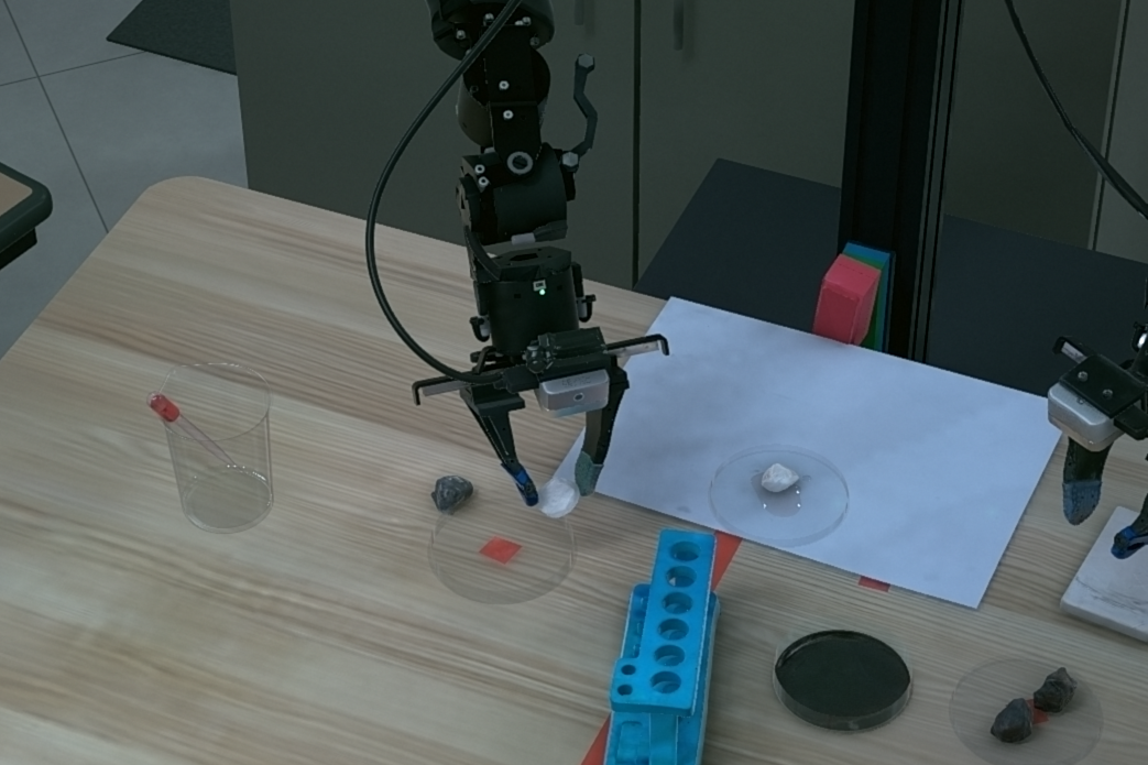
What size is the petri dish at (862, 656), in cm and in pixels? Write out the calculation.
Physical size: about 9.1 cm
Edges: (770, 674), (912, 674)
Size in pixels = 912 - 770 = 142 px
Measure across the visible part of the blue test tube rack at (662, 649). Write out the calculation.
Physical size: about 5.6 cm
Edges: (623, 646), (711, 657)
Size in pixels = sqrt((711 - 623)^2 + (657 - 646)^2) = 89 px
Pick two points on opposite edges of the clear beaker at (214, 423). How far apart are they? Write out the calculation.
Physical size: about 11.4 cm
Edges: (214, 362), (214, 533)
Size in pixels = 533 - 362 = 171 px
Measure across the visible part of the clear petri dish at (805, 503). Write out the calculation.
Physical size: about 9.4 cm
Edges: (707, 495), (849, 495)
Size in pixels = 849 - 707 = 142 px
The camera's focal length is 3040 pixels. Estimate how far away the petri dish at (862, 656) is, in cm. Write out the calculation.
Distance from the camera = focal length * physical size / size in pixels = 3040 * 9.1 / 142 = 194.8 cm
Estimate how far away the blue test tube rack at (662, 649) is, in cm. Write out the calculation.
Distance from the camera = focal length * physical size / size in pixels = 3040 * 5.6 / 89 = 191.3 cm
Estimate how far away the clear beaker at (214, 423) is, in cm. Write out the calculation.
Distance from the camera = focal length * physical size / size in pixels = 3040 * 11.4 / 171 = 202.7 cm
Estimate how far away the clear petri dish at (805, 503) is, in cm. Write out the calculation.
Distance from the camera = focal length * physical size / size in pixels = 3040 * 9.4 / 142 = 201.2 cm
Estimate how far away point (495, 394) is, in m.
1.922
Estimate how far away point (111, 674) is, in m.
1.935
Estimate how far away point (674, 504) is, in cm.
202.8
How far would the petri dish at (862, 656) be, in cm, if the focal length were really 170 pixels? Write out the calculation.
Distance from the camera = focal length * physical size / size in pixels = 170 * 9.1 / 142 = 10.9 cm
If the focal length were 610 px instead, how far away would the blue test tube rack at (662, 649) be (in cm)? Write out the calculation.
Distance from the camera = focal length * physical size / size in pixels = 610 * 5.6 / 89 = 38.4 cm
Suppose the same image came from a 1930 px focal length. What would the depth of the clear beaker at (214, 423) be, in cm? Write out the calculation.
Distance from the camera = focal length * physical size / size in pixels = 1930 * 11.4 / 171 = 128.7 cm
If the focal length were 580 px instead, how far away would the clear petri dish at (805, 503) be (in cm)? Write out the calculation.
Distance from the camera = focal length * physical size / size in pixels = 580 * 9.4 / 142 = 38.4 cm
